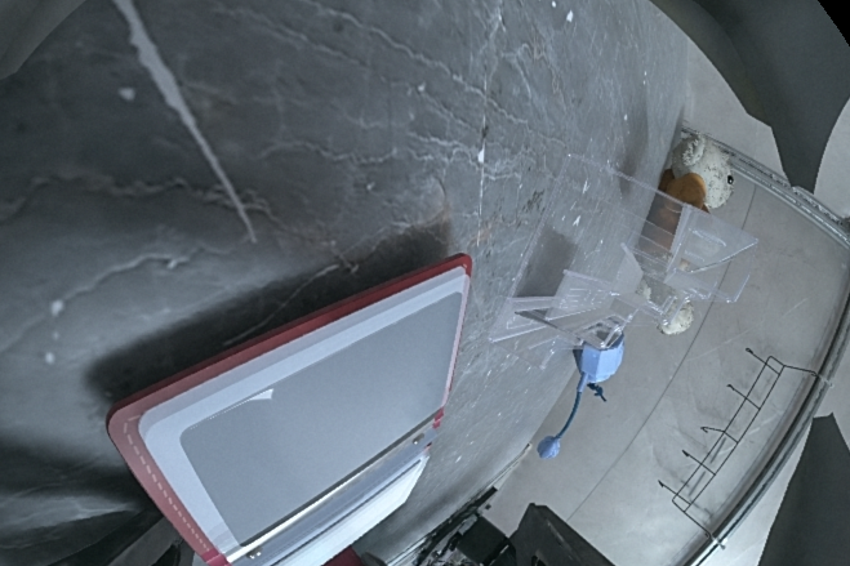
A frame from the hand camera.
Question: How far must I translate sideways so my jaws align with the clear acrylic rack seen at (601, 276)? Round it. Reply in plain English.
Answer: It comes to 0.10 metres to the right.

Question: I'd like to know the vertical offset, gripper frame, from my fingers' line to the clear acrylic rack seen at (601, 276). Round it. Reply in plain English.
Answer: 0.05 metres up.

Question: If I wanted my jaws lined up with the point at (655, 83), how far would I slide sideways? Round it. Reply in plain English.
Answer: Something like 0.24 metres to the right.

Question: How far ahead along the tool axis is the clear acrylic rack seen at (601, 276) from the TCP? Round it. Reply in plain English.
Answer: Roughly 0.09 metres ahead of the tips.

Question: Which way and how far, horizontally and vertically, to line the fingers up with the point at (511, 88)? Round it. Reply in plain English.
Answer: Needs 0.05 metres to the right and 0.12 metres up to point at the point at (511, 88).

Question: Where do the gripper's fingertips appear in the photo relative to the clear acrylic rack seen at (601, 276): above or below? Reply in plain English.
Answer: The gripper's fingertips appear below the clear acrylic rack seen at (601, 276) in the photo.

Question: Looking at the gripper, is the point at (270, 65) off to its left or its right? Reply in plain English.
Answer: Should be left.

